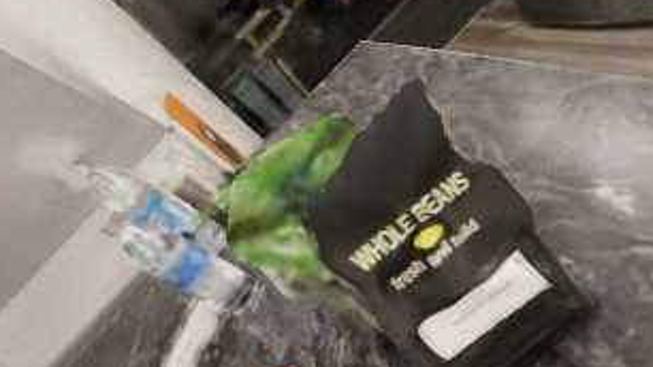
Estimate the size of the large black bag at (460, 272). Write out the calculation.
True size ≈ 19.9 cm
Edges: (350, 147), (537, 360)
Size in pixels = sqrt((537 - 350)^2 + (360 - 147)^2) = 283 px
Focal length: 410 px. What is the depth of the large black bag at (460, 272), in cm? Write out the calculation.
Distance = focal length * true size / size in pixels = 410 * 19.9 / 283 = 28.8 cm
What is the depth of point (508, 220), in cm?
25.8
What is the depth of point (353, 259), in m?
0.277
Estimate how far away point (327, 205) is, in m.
0.260
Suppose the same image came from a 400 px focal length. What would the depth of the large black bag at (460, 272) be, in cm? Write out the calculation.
Distance = focal length * true size / size in pixels = 400 * 19.9 / 283 = 28.1 cm
